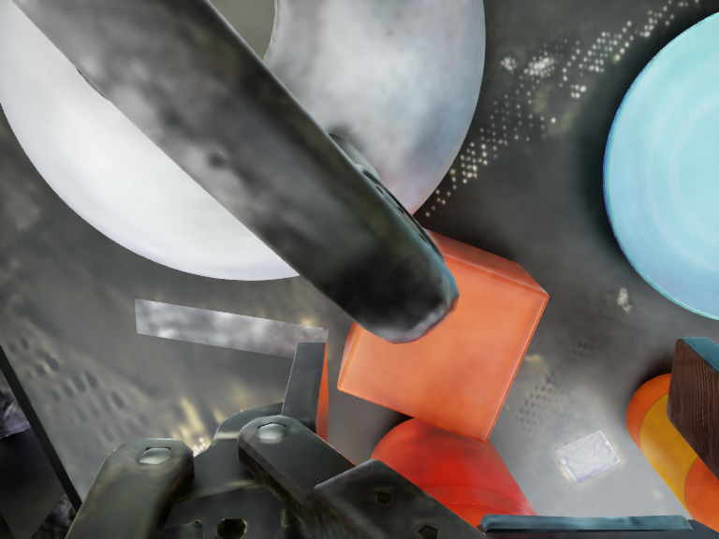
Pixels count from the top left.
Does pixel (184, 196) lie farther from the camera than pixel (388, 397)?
No.

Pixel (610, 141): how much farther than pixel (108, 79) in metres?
Roughly 0.12 meters.

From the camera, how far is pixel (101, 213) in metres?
Roughly 0.17 meters.

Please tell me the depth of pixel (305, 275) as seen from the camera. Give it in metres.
Roughly 0.10 meters.

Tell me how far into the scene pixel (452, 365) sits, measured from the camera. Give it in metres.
Roughly 0.19 meters.

